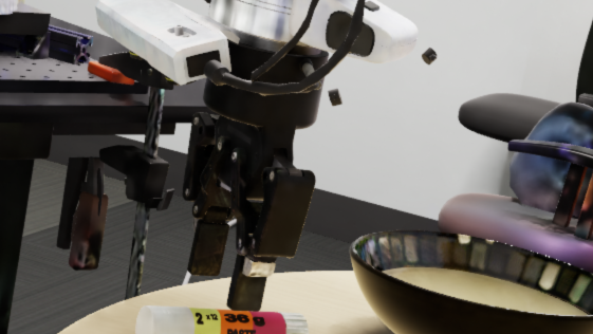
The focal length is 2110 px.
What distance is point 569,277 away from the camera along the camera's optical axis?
1.56 meters

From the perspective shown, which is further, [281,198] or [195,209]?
[195,209]

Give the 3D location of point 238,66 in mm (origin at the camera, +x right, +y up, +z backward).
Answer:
(-36, 63, -1322)

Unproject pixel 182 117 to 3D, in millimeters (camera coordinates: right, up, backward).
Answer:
(-101, 44, -1875)

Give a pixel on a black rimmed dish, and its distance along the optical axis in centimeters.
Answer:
(494, 286), 157.5 centimeters

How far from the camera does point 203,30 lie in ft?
4.17

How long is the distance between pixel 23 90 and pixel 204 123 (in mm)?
434

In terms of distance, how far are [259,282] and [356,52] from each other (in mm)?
166

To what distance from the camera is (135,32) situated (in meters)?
1.29

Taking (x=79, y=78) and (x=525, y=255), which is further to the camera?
(x=79, y=78)

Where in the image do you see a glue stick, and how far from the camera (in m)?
(217, 331), 1.369 m

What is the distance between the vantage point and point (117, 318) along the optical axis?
1424 millimetres

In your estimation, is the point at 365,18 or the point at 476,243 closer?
the point at 365,18

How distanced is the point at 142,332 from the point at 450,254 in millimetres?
307

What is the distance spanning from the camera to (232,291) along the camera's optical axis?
1353 millimetres

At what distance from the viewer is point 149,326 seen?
1354 millimetres

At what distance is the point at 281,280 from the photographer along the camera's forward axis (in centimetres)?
160.4

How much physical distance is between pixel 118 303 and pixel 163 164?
0.39 meters

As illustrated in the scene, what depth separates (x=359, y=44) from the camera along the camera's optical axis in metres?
1.30
